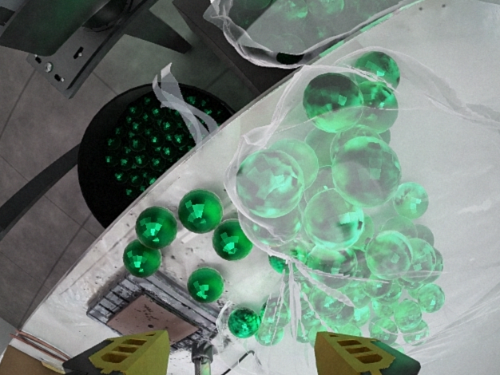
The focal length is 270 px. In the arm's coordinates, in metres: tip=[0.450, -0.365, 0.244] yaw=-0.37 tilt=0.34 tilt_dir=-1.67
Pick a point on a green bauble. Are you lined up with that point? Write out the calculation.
Green bauble: pixel (248, 320)
Going straight down, the gripper lands at: (226, 185)
Error right in the picture ≈ 0.025 m
Error up in the picture ≈ -0.202 m
Picture right, in the arm's axes = (cos(yaw), sin(yaw)) = (cos(-0.37), sin(-0.37)) = (0.932, -0.362)
Picture up, in the arm's axes = (-sin(yaw), cos(yaw)) = (0.362, 0.932)
Move = error right × picture right + error up × picture up = 0.025 × (0.932, -0.362) + (-0.202) × (0.362, 0.932) = (-0.050, -0.197) m
Target = tip + move = (0.450, -0.365) + (-0.050, -0.197) = (0.400, -0.562) m
Distance to move = √((-0.050)² + (-0.197)²) = 0.203 m
Lined up (within 0.02 m)? 0.203 ≥ 0.02, so no
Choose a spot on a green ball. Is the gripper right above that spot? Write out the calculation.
Green ball: pixel (148, 261)
Going straight down, the gripper lands at: (226, 185)
Error right in the picture ≈ -0.097 m
Error up in the picture ≈ -0.072 m
Picture right, in the arm's axes = (cos(yaw), sin(yaw)) = (cos(-0.37), sin(-0.37)) = (0.932, -0.362)
Picture up, in the arm's axes = (-sin(yaw), cos(yaw)) = (0.362, 0.932)
Move = error right × picture right + error up × picture up = -0.097 × (0.932, -0.362) + (-0.072) × (0.362, 0.932) = (-0.116, -0.032) m
Target = tip + move = (0.450, -0.365) + (-0.116, -0.032) = (0.334, -0.397) m
Distance to move = √((-0.116)² + (-0.032)²) = 0.120 m
Lined up (within 0.02 m)? 0.120 ≥ 0.02, so no
